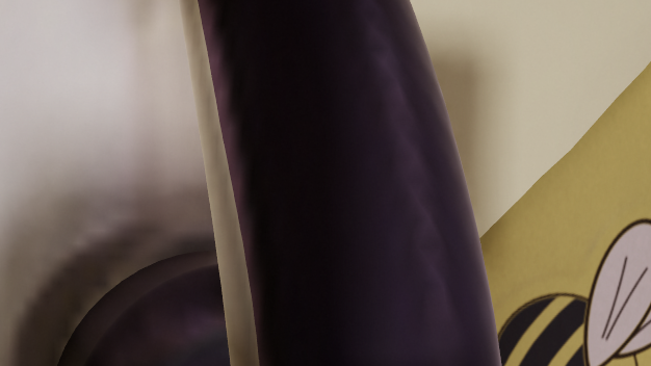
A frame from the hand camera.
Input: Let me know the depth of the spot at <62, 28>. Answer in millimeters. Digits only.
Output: 140
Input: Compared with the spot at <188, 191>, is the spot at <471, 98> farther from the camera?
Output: Yes
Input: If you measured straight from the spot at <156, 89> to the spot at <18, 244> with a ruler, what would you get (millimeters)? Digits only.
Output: 33
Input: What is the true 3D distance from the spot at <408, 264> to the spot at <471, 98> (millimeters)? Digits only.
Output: 179
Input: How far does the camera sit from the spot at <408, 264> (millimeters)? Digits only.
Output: 87
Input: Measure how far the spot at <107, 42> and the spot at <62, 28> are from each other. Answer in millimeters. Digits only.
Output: 8
